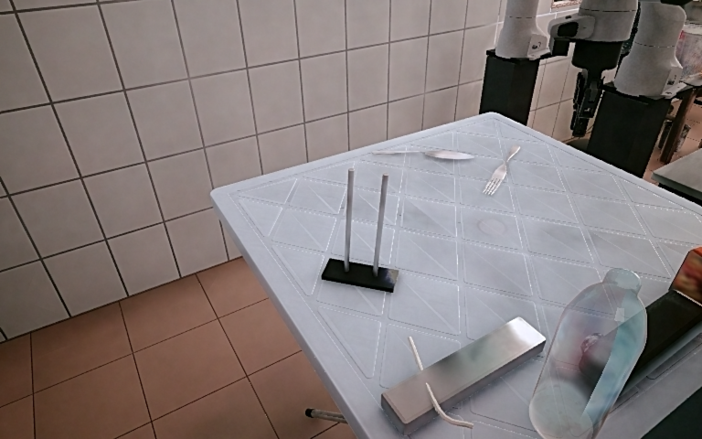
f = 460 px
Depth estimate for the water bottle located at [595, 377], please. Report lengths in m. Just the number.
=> 0.44
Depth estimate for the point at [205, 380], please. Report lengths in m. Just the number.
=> 1.49
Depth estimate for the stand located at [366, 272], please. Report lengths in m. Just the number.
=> 0.75
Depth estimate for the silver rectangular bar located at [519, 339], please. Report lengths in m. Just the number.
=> 0.61
